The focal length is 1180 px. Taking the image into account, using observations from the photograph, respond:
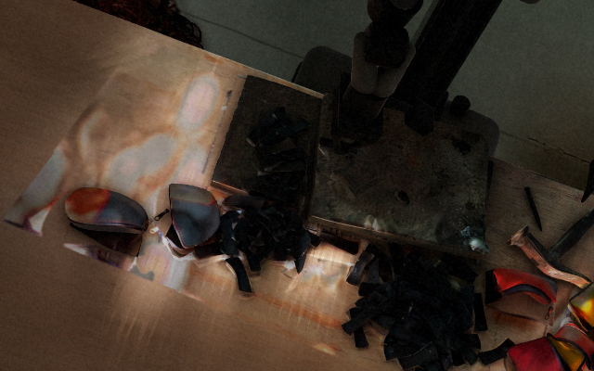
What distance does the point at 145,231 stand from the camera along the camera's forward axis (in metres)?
1.65

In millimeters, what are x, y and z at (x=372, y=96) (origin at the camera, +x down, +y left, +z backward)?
(-122, -104, -1628)

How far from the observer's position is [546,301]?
1.76 metres

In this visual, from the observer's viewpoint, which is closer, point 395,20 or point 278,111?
point 395,20

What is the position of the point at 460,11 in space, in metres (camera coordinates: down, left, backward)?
(-0.322, -0.303, -2.189)

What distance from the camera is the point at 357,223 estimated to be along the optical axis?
1.74 metres

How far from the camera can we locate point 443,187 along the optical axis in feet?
5.94

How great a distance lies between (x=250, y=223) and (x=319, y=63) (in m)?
0.97

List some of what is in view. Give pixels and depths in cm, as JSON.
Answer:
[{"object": "wooden board", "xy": [233, 159], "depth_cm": 175.9}, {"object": "black strap", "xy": [479, 318], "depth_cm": 174.4}, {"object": "pouch", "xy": [92, 217], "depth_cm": 163.3}]

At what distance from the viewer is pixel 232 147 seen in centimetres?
177.1

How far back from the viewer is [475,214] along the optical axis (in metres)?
1.80

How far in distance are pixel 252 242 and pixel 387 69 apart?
31.1 cm

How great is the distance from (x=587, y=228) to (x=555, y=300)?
166 millimetres

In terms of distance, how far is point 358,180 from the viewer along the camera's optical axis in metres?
1.78

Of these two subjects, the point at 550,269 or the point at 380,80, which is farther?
the point at 550,269

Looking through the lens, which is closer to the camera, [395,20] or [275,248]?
[395,20]

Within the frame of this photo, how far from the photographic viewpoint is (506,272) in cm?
177.1
